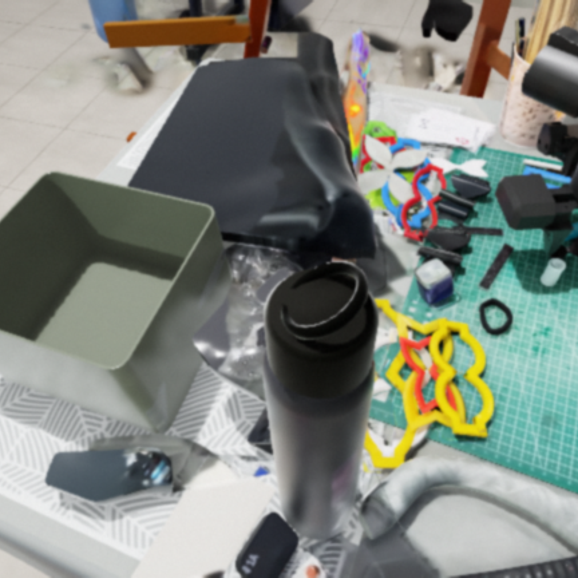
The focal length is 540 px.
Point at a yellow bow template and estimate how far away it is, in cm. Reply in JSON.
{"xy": [418, 422], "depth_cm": 50.9}
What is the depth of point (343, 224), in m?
0.57
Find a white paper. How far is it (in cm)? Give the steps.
Location: (209, 514)
Opposite edges: (171, 512), (236, 554)
Span in the image = sqrt((236 - 171)^2 + (554 - 512)^2) = 77 px
Actual span: about 6.8 cm
Depth = focal length * actual span / span in the image = 540 * 6.8 / 77 = 47.7 cm
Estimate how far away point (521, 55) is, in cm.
72.0
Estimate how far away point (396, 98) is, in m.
0.87
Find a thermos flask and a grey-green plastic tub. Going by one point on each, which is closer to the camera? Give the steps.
Thermos flask: pixel (307, 454), depth: about 32.3 cm
Grey-green plastic tub: pixel (55, 288), depth: about 64.9 cm
Depths: 32.3 < 64.9
Closer to the camera: thermos flask
